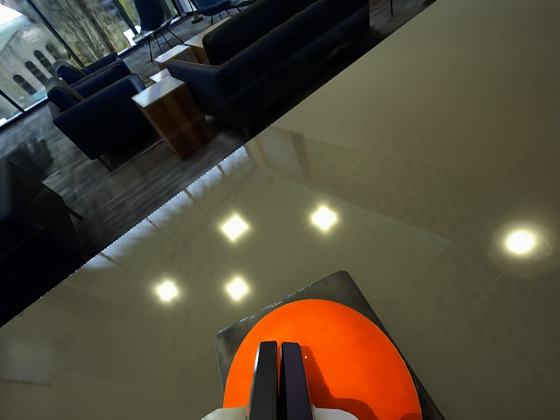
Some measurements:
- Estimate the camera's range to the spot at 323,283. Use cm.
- 15 centimeters, roughly.
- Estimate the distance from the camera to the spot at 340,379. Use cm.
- 9 centimeters, roughly.
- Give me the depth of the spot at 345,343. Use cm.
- Estimated at 10 centimeters.
